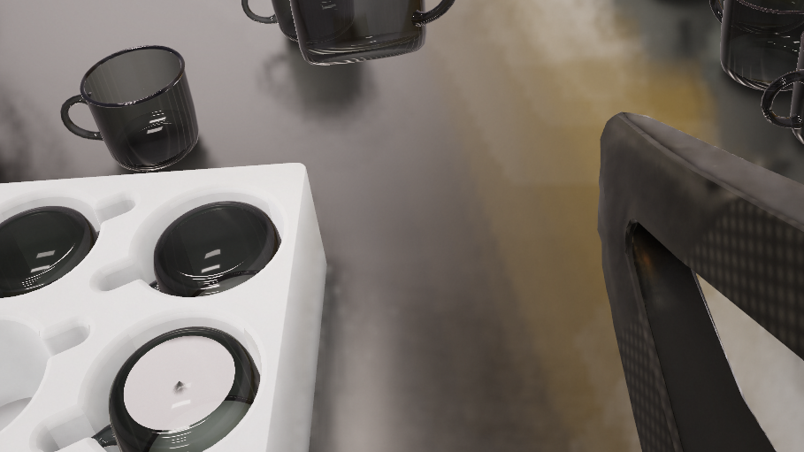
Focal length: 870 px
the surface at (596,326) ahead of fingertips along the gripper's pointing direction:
15.4 cm
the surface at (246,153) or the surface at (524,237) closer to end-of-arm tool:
the surface at (524,237)
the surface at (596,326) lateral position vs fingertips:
10.8 cm to the right
